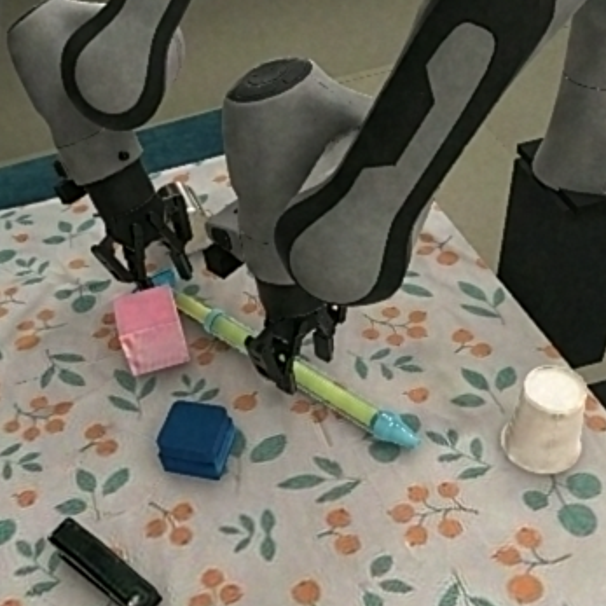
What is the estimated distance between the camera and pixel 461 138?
0.442 meters

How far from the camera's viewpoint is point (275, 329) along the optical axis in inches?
27.95

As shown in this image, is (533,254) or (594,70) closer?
(594,70)

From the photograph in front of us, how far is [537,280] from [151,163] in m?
0.643

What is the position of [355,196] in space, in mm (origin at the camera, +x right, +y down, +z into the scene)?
(33, -67, 479)

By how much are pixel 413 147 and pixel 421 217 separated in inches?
3.96

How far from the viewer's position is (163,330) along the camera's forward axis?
32.26 inches

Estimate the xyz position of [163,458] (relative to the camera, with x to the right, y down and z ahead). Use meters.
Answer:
(-0.146, 0.162, 0.725)

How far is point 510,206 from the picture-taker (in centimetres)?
116.2

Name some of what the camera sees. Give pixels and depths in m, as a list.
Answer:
- white cup (556, 397): 0.673 m
- pink cube (156, 315): 0.827 m
- clear plastic tube (337, 400): 0.767 m
- black stapler (98, 571): 0.621 m
- dark blue block (191, 423): 0.729 m

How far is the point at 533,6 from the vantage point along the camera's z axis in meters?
0.397

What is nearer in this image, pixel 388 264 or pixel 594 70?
pixel 388 264

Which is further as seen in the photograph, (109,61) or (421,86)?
(109,61)

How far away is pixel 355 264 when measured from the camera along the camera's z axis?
0.500 meters

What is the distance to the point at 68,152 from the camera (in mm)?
804

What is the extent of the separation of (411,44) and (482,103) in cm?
5.2

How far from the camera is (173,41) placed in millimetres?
765

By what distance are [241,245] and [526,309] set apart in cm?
66.7
